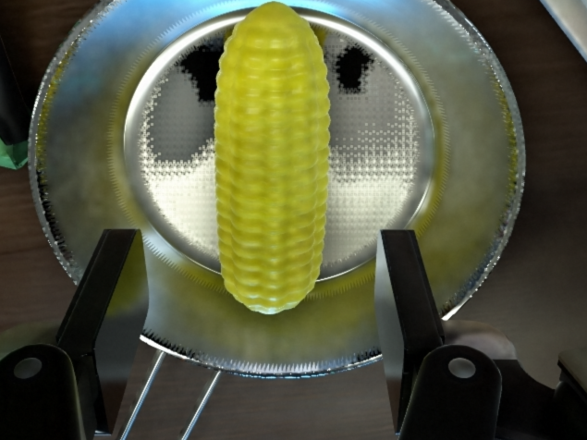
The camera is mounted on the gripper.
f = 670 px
The breadth of the yellow corn cob is about 3 centimetres.
Judging from the image, the yellow corn cob is about 9 centimetres long.
